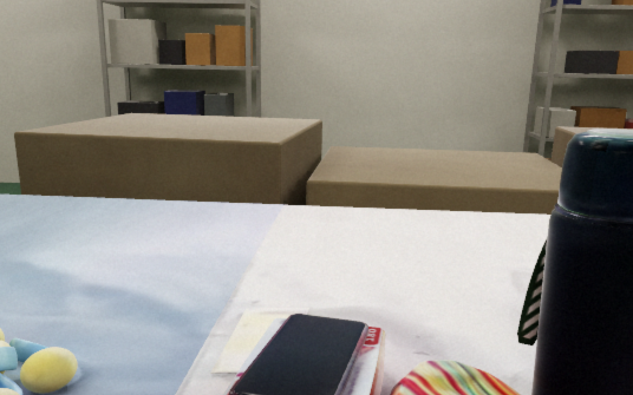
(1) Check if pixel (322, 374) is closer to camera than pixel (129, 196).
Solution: Yes.
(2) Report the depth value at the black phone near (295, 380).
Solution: About 0.428 metres.
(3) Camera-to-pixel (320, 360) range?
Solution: About 0.462 metres.
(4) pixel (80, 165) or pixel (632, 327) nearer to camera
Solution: Pixel (632, 327).
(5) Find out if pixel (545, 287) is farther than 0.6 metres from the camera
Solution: No.
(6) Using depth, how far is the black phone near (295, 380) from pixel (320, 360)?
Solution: About 0.038 metres.
